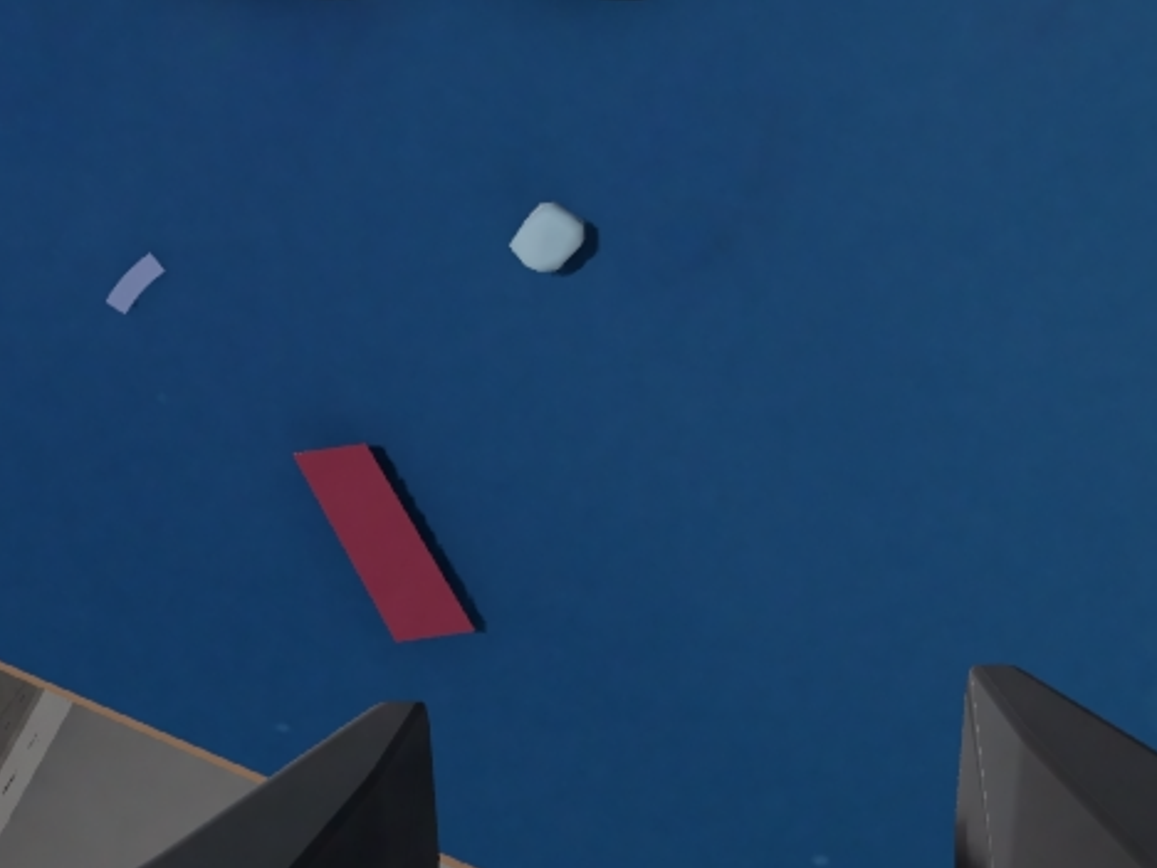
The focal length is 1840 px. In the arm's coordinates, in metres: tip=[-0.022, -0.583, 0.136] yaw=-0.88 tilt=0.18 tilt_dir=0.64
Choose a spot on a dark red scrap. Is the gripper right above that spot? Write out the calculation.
Dark red scrap: at (433, 609)
Where the gripper would land: (681, 297)
Offset right in the picture ≈ -0.034 m
Offset up in the picture ≈ -0.044 m
Picture right, in the arm's axes = (cos(yaw), sin(yaw)) = (cos(-0.88), sin(-0.88)) = (0.637, -0.771)
Picture up, in the arm's axes = (-sin(yaw), cos(yaw)) = (0.771, 0.637)
Move = offset right · picture right + offset up · picture up = -0.034 · (0.637, -0.771) + (-0.044) · (0.771, 0.637) = (-0.056, -0.002) m
Target = tip + move = (-0.022, -0.583) + (-0.056, -0.002) = (-0.078, -0.585) m
Length of the move = √((-0.056)² + (-0.002)²) = 0.056 m
Lined up (within 0.02 m)? 0.056 ≥ 0.02, so no
